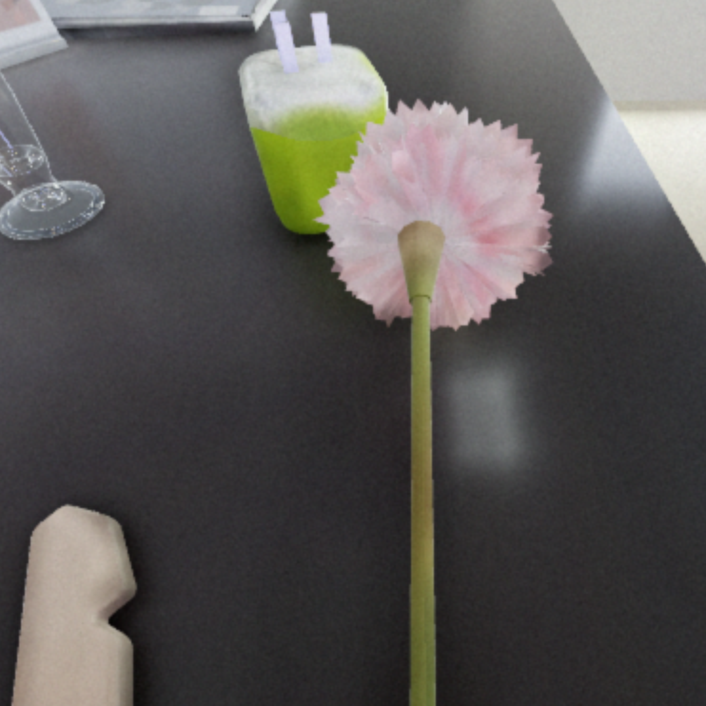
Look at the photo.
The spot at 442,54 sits 16 inches from the camera.
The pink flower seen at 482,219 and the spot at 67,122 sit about 14 inches from each other.
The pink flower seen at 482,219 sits 5 inches from the camera.
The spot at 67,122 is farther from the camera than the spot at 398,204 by 10 inches.
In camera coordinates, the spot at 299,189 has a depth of 9 inches.
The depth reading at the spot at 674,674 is 4 inches.
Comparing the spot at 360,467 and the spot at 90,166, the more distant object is the spot at 90,166.
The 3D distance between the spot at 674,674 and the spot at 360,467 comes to 4 inches.
